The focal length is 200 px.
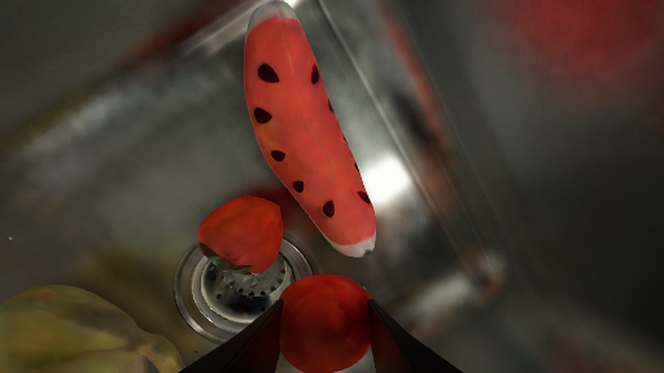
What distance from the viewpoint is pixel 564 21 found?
62 millimetres

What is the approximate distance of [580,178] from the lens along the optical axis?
0.271 ft

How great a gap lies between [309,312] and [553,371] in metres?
0.148

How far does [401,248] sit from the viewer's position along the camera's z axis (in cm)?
17.4

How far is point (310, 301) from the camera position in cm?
9.1

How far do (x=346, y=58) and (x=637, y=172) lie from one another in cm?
14.2

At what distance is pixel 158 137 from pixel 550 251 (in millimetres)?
257

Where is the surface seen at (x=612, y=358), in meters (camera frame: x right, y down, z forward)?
(0.141, 0.086, 0.101)

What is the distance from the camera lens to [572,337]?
0.380 feet

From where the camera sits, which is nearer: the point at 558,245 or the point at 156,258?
the point at 558,245

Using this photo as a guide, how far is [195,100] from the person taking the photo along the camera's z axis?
13.3cm

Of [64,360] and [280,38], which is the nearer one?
[280,38]

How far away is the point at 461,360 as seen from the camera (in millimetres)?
141

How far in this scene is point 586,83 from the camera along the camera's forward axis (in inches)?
2.56

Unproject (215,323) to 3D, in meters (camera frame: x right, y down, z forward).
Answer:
(-0.102, 0.120, 0.176)

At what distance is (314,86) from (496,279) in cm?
19.9
